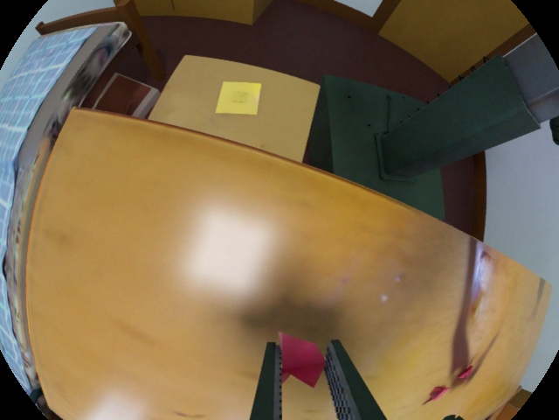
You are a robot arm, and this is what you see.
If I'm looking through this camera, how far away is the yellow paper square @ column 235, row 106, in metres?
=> about 0.473 metres
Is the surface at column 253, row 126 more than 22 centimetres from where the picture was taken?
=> yes
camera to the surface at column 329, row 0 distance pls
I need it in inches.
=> about 42.1 inches
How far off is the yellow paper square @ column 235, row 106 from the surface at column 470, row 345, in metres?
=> about 0.690 metres
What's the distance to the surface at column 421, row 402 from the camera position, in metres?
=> about 0.182 metres
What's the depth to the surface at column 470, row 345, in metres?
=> about 0.204 metres
